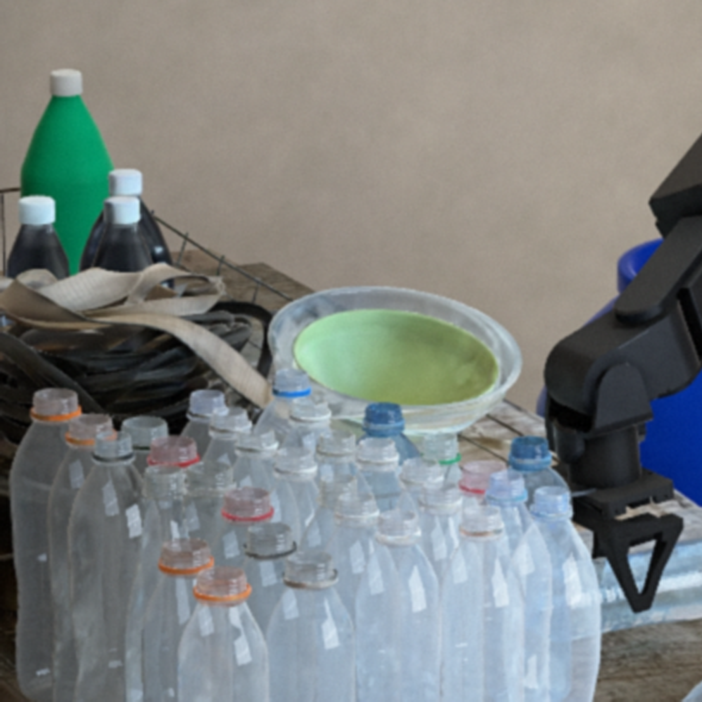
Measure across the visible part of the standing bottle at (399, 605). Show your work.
True span ≈ 6.0 cm
Edge pixels: (353, 605), (441, 605)
Span in pixels = 441 - 353 = 88 px
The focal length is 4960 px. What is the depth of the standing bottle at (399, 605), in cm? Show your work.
Distance = focal length * true span / span in pixels = 4960 * 6.0 / 88 = 338.2 cm
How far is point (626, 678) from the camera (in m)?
3.768
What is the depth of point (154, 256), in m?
4.408
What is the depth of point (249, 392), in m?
3.933
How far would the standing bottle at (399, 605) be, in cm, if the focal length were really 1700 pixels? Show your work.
Distance = focal length * true span / span in pixels = 1700 * 6.0 / 88 = 115.9 cm
